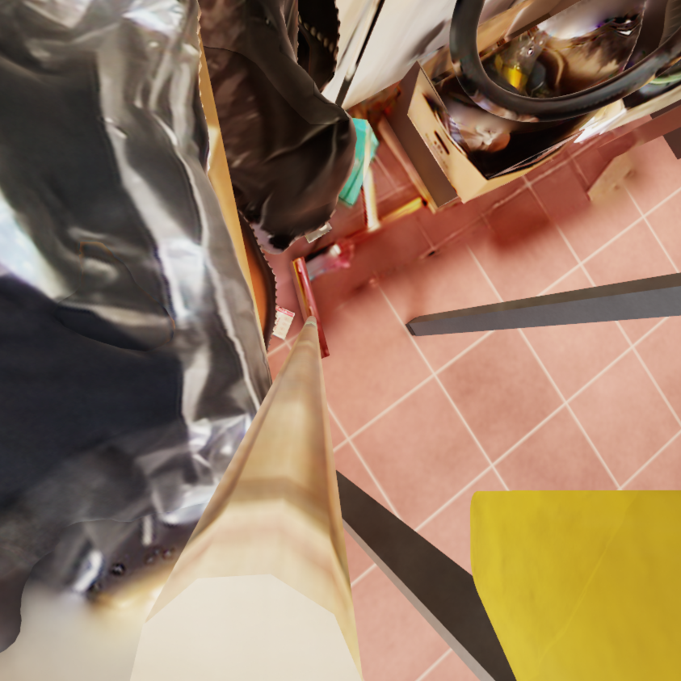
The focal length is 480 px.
### If we only count the gripper's forward direction, how far is the point at (313, 95) from the fingertips, in inches?
12.4 in.

### Still short of the point at (254, 27) after the jaws advance 7 in straight ahead? Answer yes or no.
Yes.

### Tool tip moves 6 in along its heading. Still short of the point at (297, 369) afterwards? Answer yes or no.
No.

### In this wrist-cam shot, is the point at (297, 369) right of the fingers? Answer yes or no.
Yes.

### Using the camera on my hand, how far up or down is the point at (254, 27) from where I point, in inches?
10.1 in up.

### To grab the point at (313, 95), do I steer left or right?
Right.

